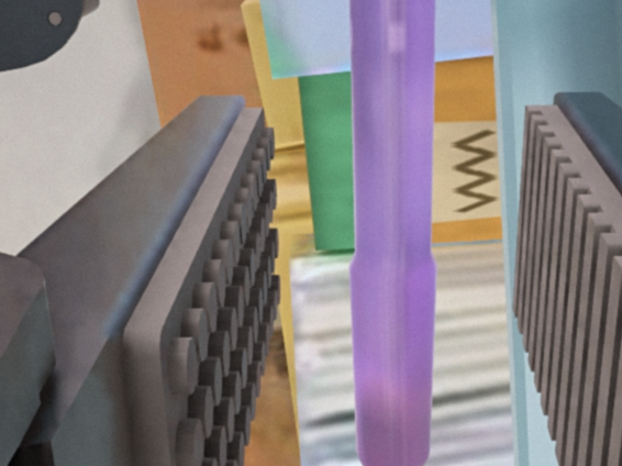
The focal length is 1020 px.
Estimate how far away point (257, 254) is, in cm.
8.7
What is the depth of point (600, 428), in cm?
6.6
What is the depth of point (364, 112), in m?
0.121
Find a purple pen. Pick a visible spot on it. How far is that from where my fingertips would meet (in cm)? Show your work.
Where the fingertips would meet: at (398, 216), depth ≈ 10.3 cm
Purple pen: at (397, 455), depth ≈ 13.9 cm
Forward = object depth - fingertip depth = 13.9 - 10.3 = 3.6 cm
Right of the fingertips ≈ 0.2 cm
Down from the fingertips ≈ 2.8 cm
Straight-line distance = √(forward² + right² + down²) = √(3.6² + 0.2² + 2.8²) = 4.6 cm
